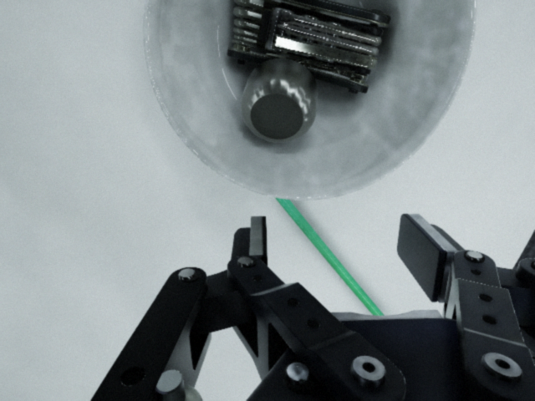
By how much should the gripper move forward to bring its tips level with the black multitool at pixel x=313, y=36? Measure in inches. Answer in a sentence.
The approach-axis offset between the TCP and the black multitool at pixel x=313, y=36 is 2 inches.
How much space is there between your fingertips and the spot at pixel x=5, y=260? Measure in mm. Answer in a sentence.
The distance separating the spot at pixel x=5, y=260 from the fingertips is 276 millimetres.
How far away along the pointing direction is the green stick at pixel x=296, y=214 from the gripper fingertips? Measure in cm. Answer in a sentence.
The approach-axis offset between the TCP and the green stick at pixel x=296, y=214 is 10 centimetres.
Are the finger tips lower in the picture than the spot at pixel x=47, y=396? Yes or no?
No.
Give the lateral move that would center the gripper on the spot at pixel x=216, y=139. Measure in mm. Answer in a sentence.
To be in line with the spot at pixel x=216, y=139, the fingertips should slide 58 millimetres to the left.
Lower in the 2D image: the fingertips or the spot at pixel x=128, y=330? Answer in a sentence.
In the 2D image, the spot at pixel x=128, y=330 appears lower than the fingertips.
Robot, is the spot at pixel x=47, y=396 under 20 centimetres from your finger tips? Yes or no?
no
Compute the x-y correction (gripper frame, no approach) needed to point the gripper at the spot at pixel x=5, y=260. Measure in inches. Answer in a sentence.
To center the spot at pixel x=5, y=260 on the tool axis, the gripper moves 10 inches to the left and 3 inches down.
